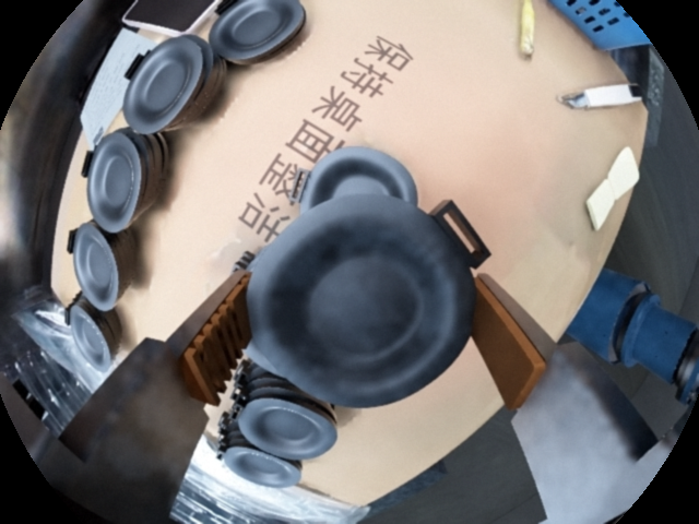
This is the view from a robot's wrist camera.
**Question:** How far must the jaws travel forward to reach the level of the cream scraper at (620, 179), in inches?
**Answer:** ~3.3 inches

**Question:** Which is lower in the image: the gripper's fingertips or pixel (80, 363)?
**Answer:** pixel (80, 363)

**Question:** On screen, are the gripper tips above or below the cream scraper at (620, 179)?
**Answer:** below

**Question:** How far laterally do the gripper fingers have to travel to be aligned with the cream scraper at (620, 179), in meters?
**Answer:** right by 0.226 meters

